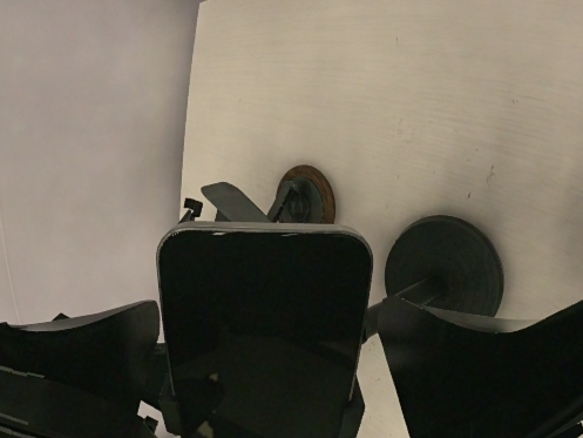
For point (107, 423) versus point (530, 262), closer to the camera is point (107, 423).
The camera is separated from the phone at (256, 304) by 0.114m.
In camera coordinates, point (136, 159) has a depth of 0.615m.
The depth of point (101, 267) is 0.628m.
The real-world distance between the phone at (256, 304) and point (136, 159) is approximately 0.591m.
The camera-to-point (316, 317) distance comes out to 0.116m.
